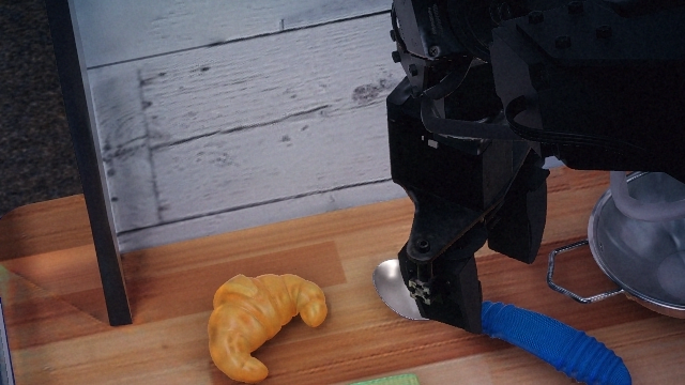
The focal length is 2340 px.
How far from the camera would you say the orange toy croissant near <233, 333> is? A rough figure will do. Write numbers in words. One hundred six centimetres
How far from the camera would you say pixel <457, 44> is? A rough figure will do. Write numbers in words. Eighty-five centimetres
How far from the camera would you say pixel <69, 29> is? A rough figure will do. Write numbers in words. Ninety-eight centimetres
How far from the camera would you say pixel <169, 341> is? A rough figure will do. Write numbers in words. One hundred eight centimetres
How far from the camera would you say pixel <441, 317> is? A rough figure will do. Write numbers in words. One hundred two centimetres
